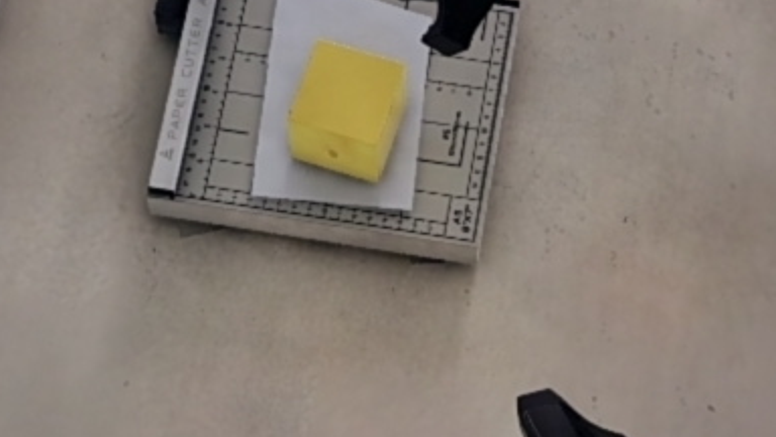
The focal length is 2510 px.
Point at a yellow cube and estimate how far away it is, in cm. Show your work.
Pixel: (352, 118)
Edges: (328, 167), (366, 52)
Size in pixels = √((366 − 328)² + (167 − 52)²) = 121 px
True size ≈ 8.2 cm
Depth = focal length × true size / size in pixels = 2510 × 8.2 / 121 = 170.1 cm
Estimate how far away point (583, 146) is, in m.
1.695
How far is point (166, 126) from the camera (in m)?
1.654
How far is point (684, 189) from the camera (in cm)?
168.4
